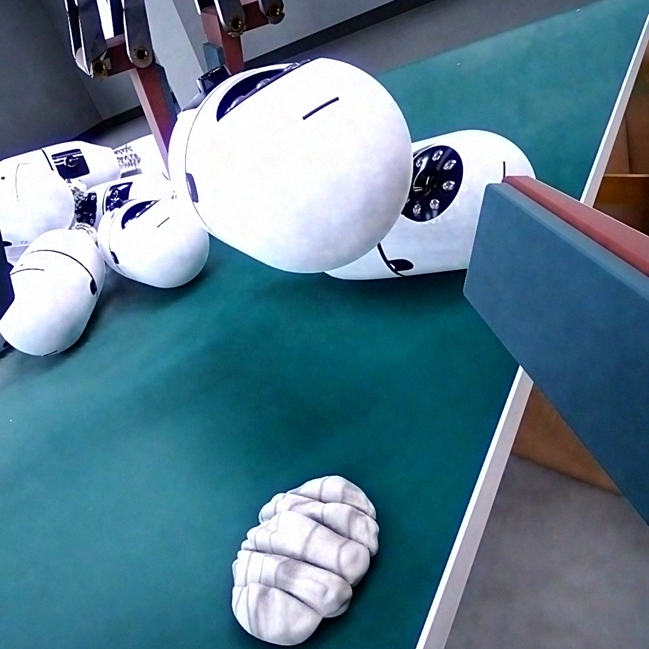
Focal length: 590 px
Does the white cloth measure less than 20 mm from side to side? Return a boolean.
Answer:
false
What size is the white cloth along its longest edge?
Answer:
~56 mm
